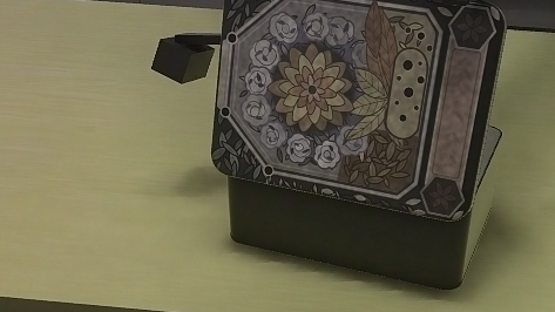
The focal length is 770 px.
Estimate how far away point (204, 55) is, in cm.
54.8
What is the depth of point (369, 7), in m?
0.446
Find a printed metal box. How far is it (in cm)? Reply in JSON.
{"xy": [357, 119], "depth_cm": 46.4}
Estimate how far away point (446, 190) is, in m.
0.459
